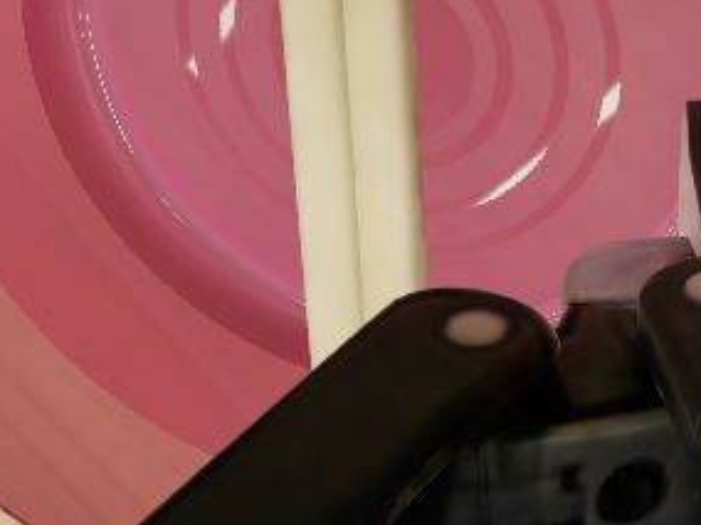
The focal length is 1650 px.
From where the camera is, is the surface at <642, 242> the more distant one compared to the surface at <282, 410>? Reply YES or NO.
YES
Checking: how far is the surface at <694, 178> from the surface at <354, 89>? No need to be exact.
3 cm
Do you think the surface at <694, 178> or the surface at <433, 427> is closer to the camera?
the surface at <433, 427>
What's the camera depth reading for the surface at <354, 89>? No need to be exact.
16 cm
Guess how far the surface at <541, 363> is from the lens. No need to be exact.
12 cm
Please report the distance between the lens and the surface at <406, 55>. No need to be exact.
16 cm
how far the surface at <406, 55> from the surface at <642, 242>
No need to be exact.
3 cm
